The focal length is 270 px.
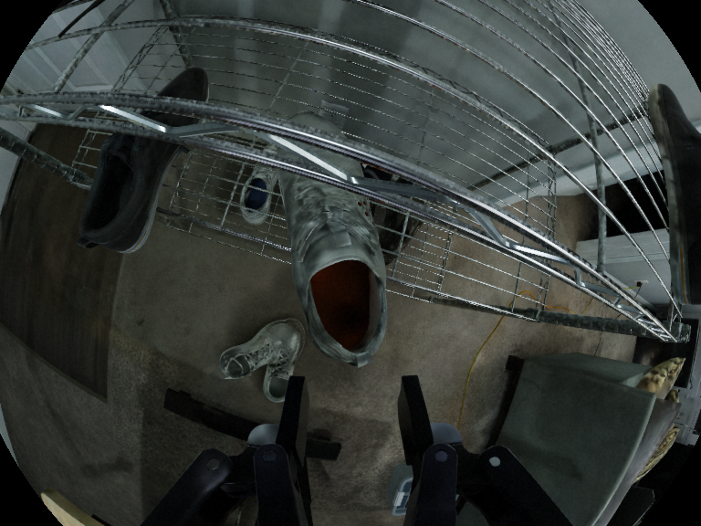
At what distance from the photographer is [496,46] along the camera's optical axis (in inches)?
12.63

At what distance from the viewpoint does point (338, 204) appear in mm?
259

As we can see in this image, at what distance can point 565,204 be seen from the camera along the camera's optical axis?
1249mm

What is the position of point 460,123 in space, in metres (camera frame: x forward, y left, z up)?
(0.585, -0.282, 0.356)

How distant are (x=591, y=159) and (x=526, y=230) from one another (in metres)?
0.78

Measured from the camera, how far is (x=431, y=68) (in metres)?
0.43

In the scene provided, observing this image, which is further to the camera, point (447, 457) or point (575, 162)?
point (575, 162)

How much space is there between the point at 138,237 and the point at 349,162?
280mm

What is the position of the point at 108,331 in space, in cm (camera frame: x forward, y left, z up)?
(72.5, 95.1, -27.0)

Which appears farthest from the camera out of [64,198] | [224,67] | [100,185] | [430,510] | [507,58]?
[64,198]

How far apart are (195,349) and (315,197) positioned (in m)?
0.84

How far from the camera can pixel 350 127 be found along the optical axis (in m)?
0.74

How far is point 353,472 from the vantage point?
892mm

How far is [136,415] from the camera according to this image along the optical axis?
718mm

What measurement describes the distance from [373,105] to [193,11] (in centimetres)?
50.7

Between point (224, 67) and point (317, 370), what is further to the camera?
point (317, 370)

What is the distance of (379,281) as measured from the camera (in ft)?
0.89
